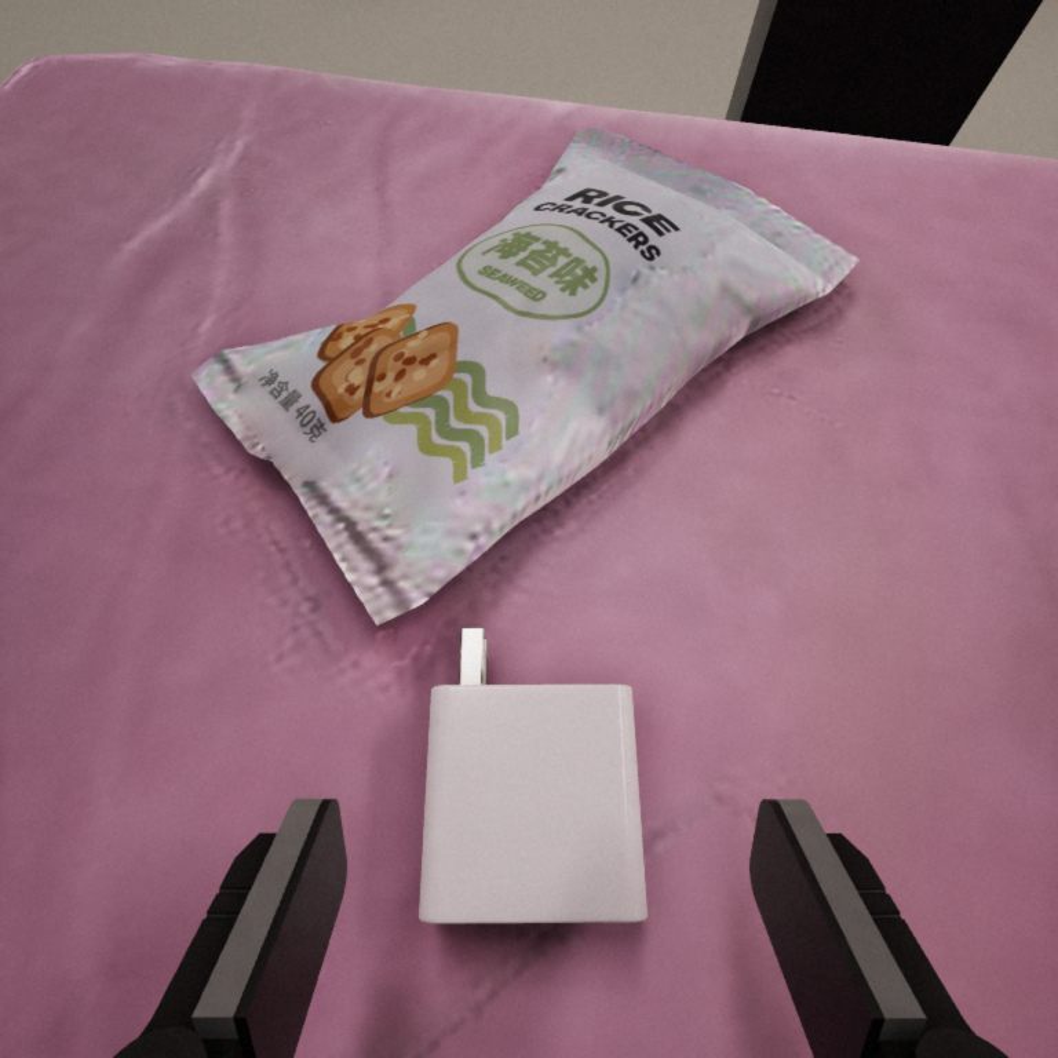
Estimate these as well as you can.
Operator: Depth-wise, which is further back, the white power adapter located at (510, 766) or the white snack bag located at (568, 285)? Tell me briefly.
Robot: The white snack bag is farther.
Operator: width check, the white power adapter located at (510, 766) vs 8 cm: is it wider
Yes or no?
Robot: No.
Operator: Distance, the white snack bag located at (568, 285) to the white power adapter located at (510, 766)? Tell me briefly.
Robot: Just about 13.5 cm.
